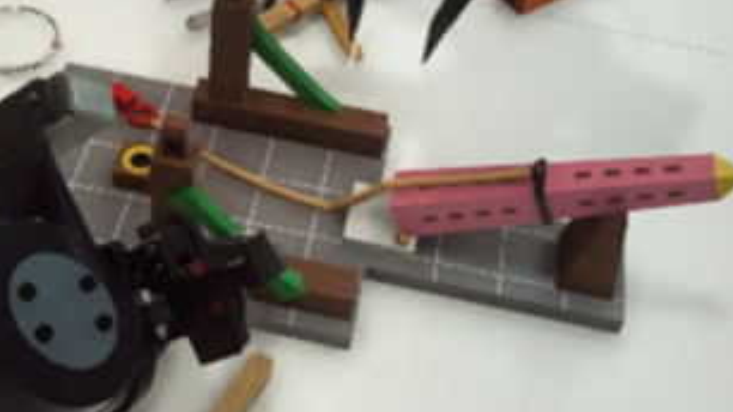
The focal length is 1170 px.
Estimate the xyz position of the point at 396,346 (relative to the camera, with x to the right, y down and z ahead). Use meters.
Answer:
(0.014, 0.068, 0.583)

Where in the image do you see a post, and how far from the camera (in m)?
(173, 142), 0.508 m

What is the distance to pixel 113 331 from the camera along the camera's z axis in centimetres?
34.9

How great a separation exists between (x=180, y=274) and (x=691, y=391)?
27.4 cm

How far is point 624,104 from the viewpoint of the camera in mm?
714

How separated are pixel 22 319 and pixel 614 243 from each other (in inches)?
12.75

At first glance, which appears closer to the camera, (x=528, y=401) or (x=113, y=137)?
(x=528, y=401)

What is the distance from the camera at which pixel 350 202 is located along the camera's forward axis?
0.601 meters

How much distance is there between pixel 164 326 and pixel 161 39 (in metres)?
0.311

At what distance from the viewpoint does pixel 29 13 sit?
699 millimetres

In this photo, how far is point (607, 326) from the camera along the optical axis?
23.68 inches

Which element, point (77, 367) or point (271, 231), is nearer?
point (77, 367)

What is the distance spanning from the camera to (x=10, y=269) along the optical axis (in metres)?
0.333

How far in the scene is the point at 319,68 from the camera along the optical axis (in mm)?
700

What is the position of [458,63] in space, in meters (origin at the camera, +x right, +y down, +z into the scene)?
(0.055, -0.086, 0.719)

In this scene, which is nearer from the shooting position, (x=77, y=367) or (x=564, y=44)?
(x=77, y=367)

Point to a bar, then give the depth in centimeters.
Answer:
(243,398), 53.8 centimeters

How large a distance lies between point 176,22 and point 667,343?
13.14 inches

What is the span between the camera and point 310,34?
0.718 m
